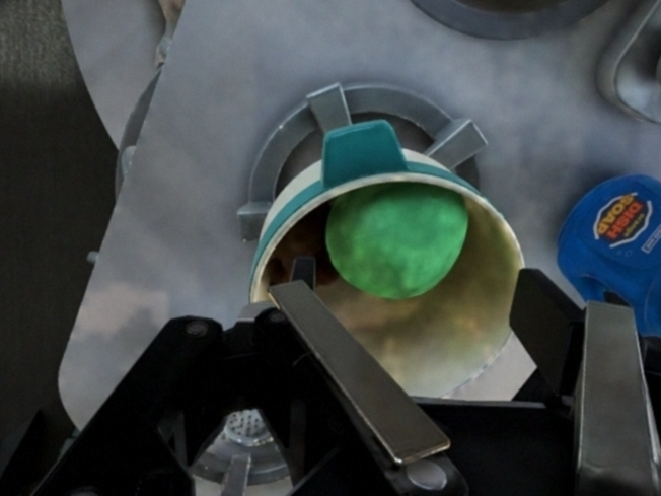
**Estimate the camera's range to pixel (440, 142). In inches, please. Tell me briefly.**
Measured from the camera, pixel (440, 142) is 10in away.

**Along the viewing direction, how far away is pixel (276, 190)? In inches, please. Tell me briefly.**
In this image, the depth of pixel (276, 190) is roughly 11in.

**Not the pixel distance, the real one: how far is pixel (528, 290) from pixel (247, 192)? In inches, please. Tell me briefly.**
The estimated distance from pixel (247, 192) to pixel (528, 290) is 7in.

